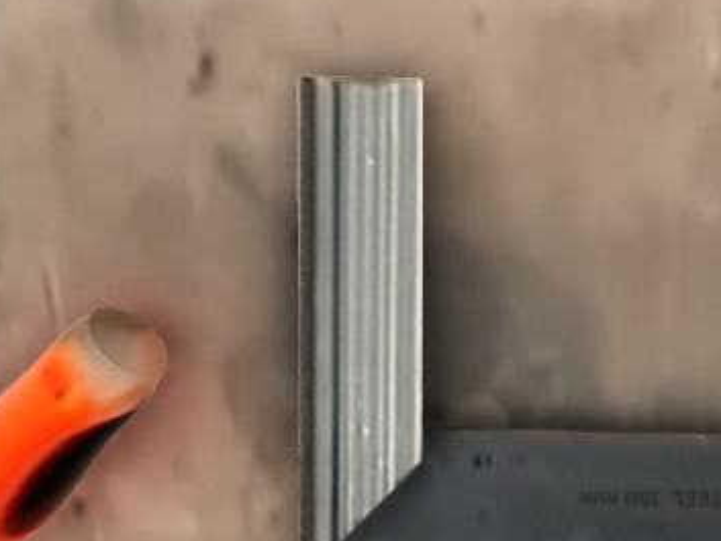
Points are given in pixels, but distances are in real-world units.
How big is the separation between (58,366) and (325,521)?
0.080 metres

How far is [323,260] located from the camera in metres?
0.137

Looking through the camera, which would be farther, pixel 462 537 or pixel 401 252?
pixel 462 537

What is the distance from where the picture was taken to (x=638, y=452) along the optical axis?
15.8 cm

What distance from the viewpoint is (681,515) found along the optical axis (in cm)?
16.2

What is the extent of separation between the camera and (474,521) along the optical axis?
15.9 cm

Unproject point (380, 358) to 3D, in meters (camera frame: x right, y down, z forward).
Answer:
(0.005, 0.022, 0.142)

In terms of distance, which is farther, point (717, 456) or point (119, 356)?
point (717, 456)

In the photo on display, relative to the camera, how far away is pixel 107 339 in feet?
0.397

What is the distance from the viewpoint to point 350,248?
13.7 cm

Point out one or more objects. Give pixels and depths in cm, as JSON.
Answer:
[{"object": "orange handled screwdriver", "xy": [56, 413], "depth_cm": 12.0}, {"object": "large steel square", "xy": [362, 360], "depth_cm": 14.2}]

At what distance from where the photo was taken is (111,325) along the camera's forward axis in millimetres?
124

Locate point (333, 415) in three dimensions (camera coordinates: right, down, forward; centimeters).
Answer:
(-0.8, 3.8, 14.4)

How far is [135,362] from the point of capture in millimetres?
123
